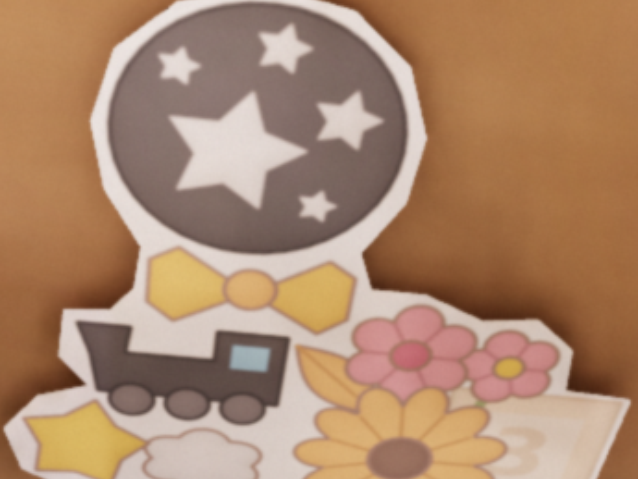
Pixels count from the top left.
the spot at (346,468) camera distance (cm):
12.8
the spot at (574,466) distance from viewpoint (cm):
12.9
viewer distance to the spot at (161,250) (cm):
10.6
the spot at (620,12) z distance from camera (cm):
9.2
camera-to-spot at (524,222) distance (cm):
10.7
depth of the spot at (196,93) (cm):
9.4
camera depth of the spot at (139,163) (cm):
9.9
distance from the spot at (161,250) to the spot at (196,93) (cm):
2.0
